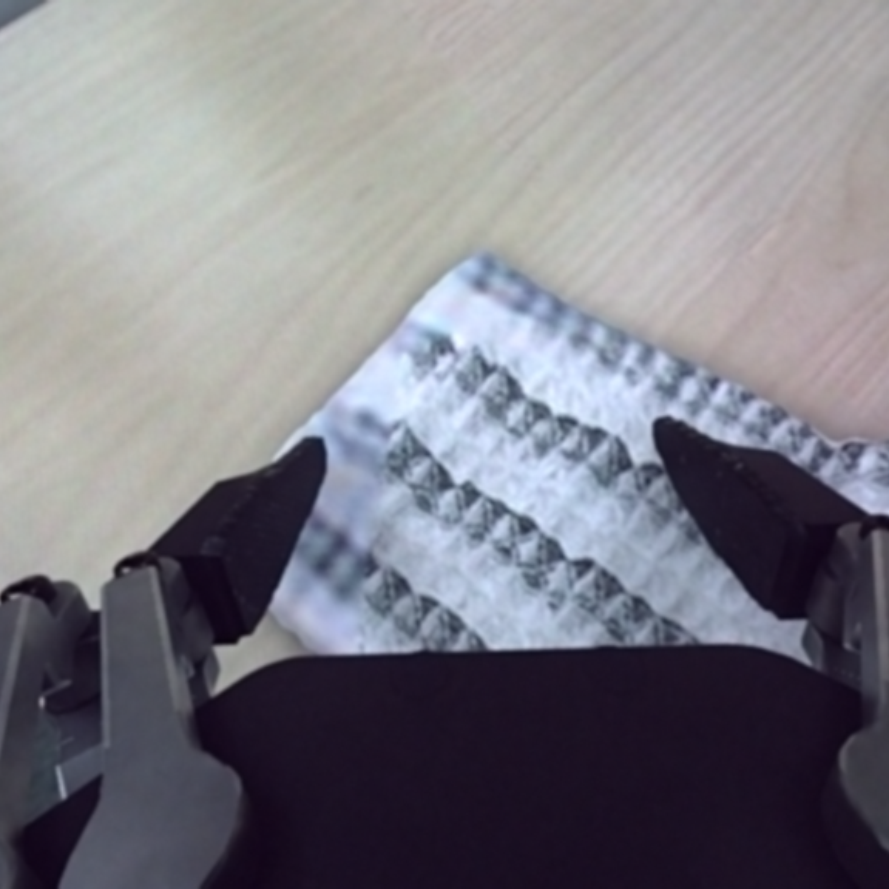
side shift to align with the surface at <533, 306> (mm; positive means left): -17
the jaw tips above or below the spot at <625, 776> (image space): above
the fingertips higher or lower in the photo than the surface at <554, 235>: lower
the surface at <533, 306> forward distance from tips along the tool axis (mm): 33
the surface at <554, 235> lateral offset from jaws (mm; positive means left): -28
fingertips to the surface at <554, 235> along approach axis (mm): 60
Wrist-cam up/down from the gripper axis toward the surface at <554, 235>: up
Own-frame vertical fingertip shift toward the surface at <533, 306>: up
